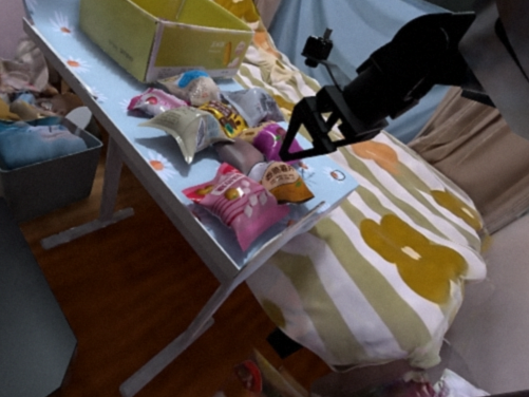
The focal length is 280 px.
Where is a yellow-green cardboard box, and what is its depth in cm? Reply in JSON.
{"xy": [102, 5], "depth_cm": 53.3}
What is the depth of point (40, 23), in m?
0.578
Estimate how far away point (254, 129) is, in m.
0.501
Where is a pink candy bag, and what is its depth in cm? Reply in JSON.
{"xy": [242, 200], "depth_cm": 34.6}
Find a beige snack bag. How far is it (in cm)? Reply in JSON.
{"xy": [185, 124], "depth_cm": 41.2}
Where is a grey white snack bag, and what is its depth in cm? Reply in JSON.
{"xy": [244, 104], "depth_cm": 55.0}
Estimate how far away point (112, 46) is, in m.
0.564
